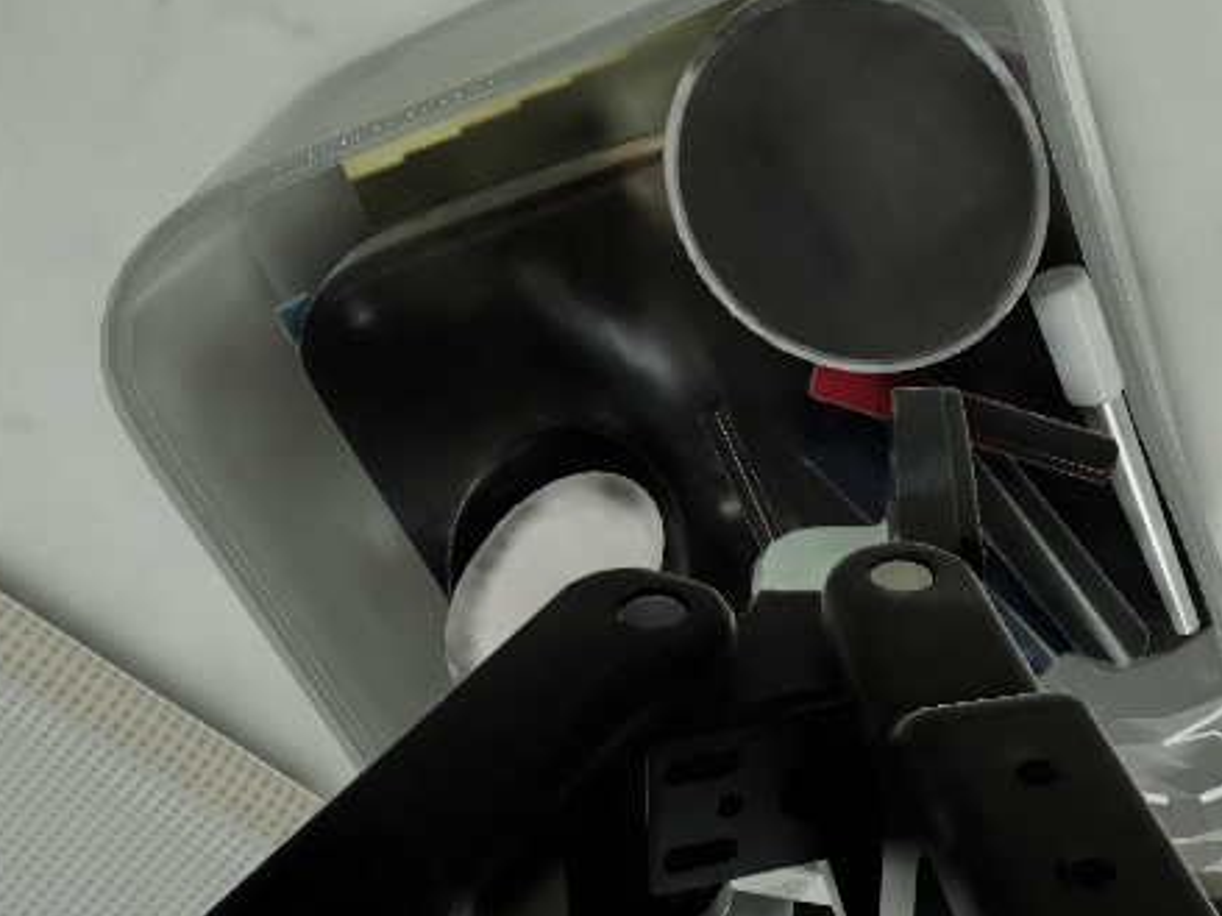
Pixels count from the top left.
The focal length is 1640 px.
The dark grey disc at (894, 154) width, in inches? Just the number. 2.3
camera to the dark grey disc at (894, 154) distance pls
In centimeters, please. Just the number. 23.3
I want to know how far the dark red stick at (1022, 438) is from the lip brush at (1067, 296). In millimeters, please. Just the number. 23
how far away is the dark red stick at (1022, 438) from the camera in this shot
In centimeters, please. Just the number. 25.1
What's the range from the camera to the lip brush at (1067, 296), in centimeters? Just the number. 24.8
